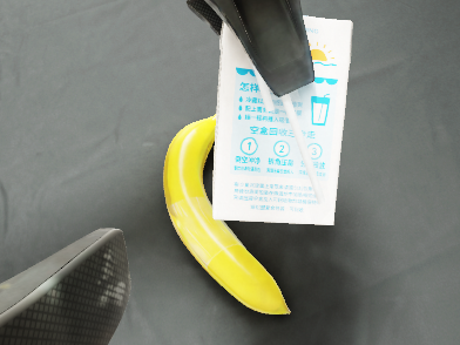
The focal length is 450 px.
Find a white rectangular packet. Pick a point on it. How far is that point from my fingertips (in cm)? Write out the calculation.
Where the fingertips would meet: at (312, 253), depth: about 12.6 cm
White rectangular packet: at (266, 153), depth: about 23.0 cm
Ahead = object depth - fingertip depth = 23.0 - 12.6 = 10.4 cm
Right of the fingertips: about -2.0 cm
Down from the fingertips: about -3.2 cm
Straight-line distance = sqrt(ahead^2 + right^2 + down^2) = sqrt(10.4^2 + (-2.0)^2 + (-3.2)^2) = 11.1 cm
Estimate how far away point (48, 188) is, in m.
0.406
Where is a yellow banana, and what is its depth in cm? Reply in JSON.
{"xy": [225, 258], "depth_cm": 33.7}
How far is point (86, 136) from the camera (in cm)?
43.2
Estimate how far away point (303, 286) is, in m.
0.362
